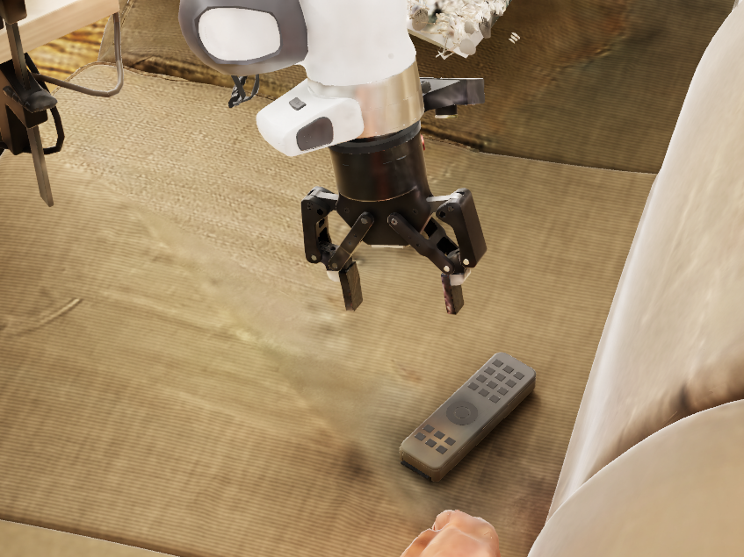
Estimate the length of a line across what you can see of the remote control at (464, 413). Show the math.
Real span ≈ 4.5 cm
Endpoints: (448, 397), (485, 435)
Span in pixels = √((485 - 448)² + (435 - 397)²) = 53 px
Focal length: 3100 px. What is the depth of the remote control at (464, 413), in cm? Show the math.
Distance = focal length · real span / span in pixels = 3100 · 4.5 / 53 = 263.2 cm
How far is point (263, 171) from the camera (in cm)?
275.2
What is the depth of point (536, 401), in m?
2.57
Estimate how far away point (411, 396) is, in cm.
256.6
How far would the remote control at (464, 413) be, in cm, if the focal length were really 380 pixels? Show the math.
Distance = focal length · real span / span in pixels = 380 · 4.5 / 53 = 32.3 cm
